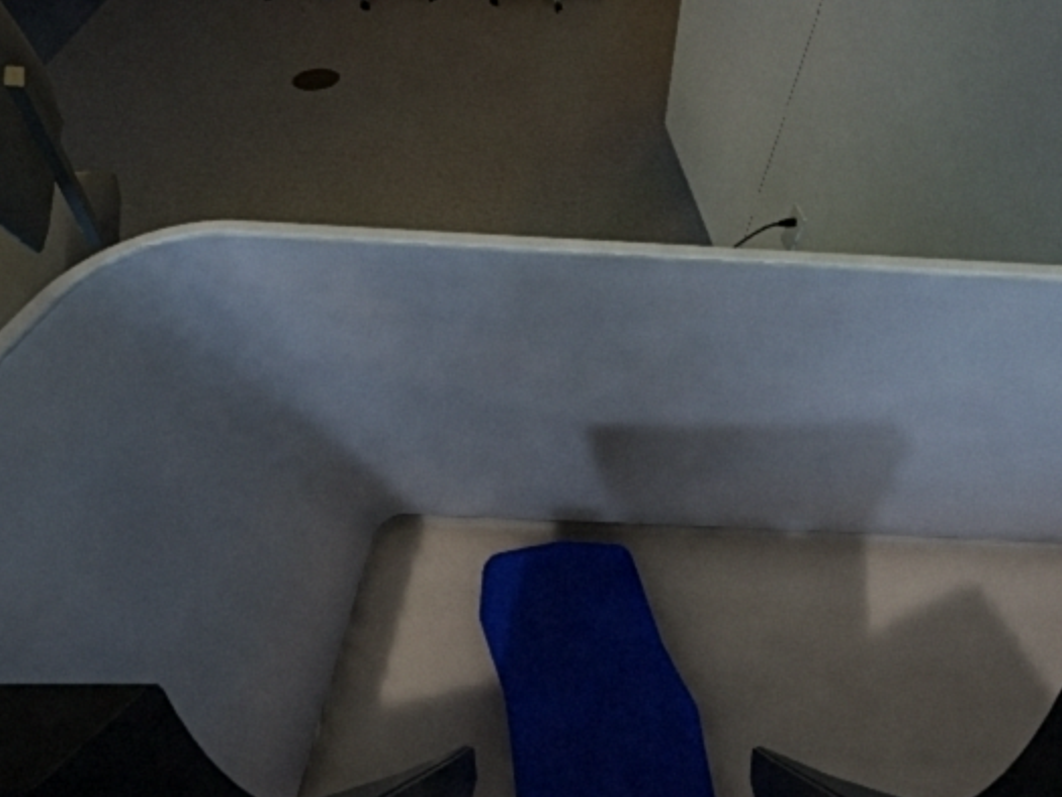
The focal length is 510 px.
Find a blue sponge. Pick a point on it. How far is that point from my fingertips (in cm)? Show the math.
Where the fingertips would meet: pixel (612, 759), depth ≈ 13.7 cm
Blue sponge: pixel (543, 601), depth ≈ 18.9 cm
Ahead = object depth - fingertip depth = 18.9 - 13.7 = 5.2 cm
Right of the fingertips ≈ -2.5 cm
Down from the fingertips ≈ -2.2 cm
Straight-line distance = sqrt(ahead^2 + right^2 + down^2) = sqrt(5.2^2 + (-2.5)^2 + (-2.2)^2) = 6.2 cm
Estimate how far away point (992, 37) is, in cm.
75.6
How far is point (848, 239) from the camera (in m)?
1.148
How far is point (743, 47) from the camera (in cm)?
156.3
